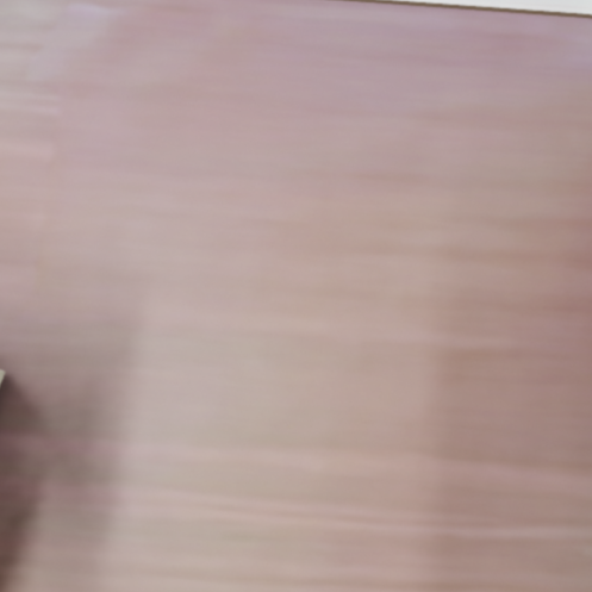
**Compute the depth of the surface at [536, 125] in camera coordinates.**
~39.2 cm.

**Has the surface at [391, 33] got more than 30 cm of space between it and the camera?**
Yep.

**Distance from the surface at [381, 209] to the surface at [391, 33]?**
~8.2 cm.

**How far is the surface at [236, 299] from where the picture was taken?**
~38.5 cm.

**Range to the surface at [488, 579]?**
~36.3 cm.

